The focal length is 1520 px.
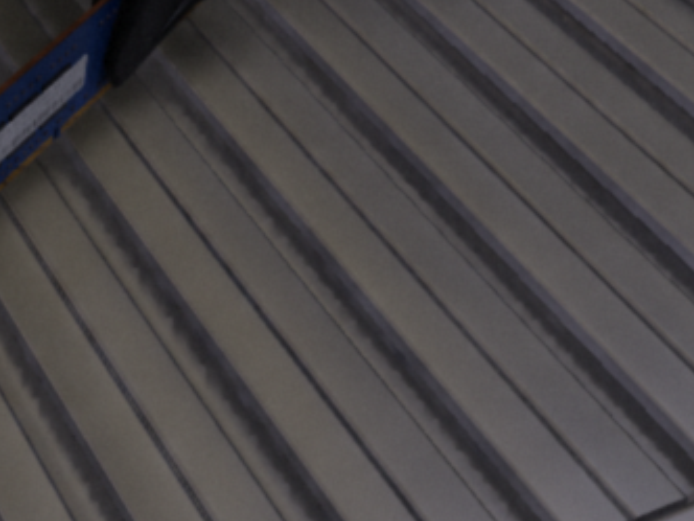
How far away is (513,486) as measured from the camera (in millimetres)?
340

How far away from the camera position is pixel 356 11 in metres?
0.458

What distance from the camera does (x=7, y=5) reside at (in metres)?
0.444

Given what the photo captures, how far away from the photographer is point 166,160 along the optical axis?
0.400m

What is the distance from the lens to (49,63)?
0.336 metres

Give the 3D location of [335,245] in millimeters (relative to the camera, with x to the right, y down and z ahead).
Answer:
(-3, -4, 384)

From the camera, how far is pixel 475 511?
0.328 meters

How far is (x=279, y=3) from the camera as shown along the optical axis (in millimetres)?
458

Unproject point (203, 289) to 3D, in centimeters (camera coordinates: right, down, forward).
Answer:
(-3.4, 0.7, 36.7)

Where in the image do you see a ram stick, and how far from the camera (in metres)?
(72, 82), 0.350 metres

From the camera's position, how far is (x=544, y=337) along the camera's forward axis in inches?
14.93
